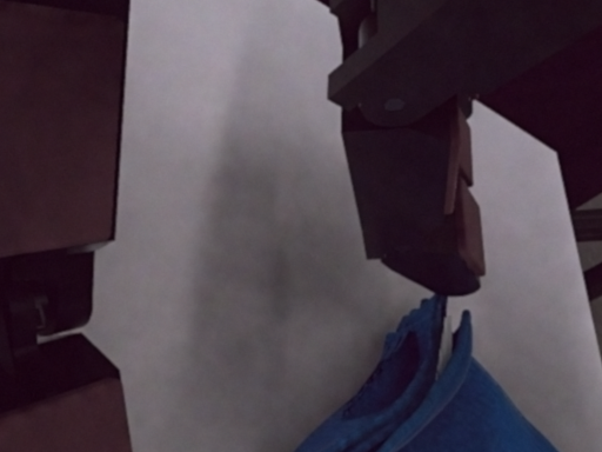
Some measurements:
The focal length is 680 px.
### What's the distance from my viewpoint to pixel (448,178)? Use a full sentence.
The z-distance from the camera to pixel (448,178) is 6 inches.

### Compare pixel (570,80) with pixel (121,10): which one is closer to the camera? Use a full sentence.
Of the two, pixel (570,80) and pixel (121,10), the one nearest the camera is pixel (121,10).

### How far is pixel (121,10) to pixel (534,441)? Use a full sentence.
Pixel (534,441) lies at a distance from pixel (121,10) of about 8 inches.

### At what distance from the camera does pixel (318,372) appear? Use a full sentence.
The distance between the lens and pixel (318,372) is 9 inches.

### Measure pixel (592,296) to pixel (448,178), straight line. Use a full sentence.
The distance from pixel (592,296) to pixel (448,178) is 56 inches.

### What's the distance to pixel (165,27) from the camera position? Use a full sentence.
The depth of pixel (165,27) is 10 inches.

